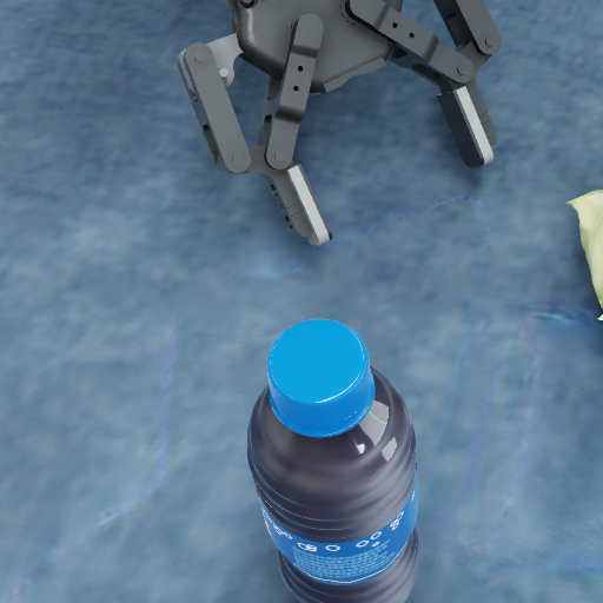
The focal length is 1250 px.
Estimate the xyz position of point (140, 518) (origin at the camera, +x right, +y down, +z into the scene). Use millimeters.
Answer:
(-68, 92, 529)

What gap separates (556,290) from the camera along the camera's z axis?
575 millimetres

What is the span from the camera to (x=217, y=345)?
575 mm

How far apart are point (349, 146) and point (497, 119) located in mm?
77

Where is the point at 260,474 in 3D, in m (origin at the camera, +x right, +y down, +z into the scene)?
(-0.013, 0.055, 0.400)

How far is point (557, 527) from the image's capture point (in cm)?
50.9

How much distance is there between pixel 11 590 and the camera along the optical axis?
516 mm

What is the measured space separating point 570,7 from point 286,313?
9.62 inches

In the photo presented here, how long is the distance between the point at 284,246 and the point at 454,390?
0.372ft

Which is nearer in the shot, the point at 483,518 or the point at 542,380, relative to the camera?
the point at 483,518

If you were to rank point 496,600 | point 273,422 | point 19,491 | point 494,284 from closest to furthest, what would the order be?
point 273,422 < point 496,600 < point 19,491 < point 494,284

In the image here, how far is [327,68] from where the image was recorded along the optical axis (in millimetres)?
563

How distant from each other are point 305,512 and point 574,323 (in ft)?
0.70

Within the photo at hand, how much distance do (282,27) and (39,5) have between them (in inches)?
8.79

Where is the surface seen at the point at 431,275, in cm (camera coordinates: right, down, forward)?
(6.1, -1.2, 58.7)

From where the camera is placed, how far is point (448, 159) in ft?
2.05

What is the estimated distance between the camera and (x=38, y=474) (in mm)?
546

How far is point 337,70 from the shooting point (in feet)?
1.85

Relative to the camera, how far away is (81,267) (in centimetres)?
60.9

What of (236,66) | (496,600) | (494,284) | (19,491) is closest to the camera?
(496,600)

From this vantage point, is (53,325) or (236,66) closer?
(53,325)

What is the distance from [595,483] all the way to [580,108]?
21.0 cm

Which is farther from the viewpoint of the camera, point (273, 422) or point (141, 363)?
point (141, 363)
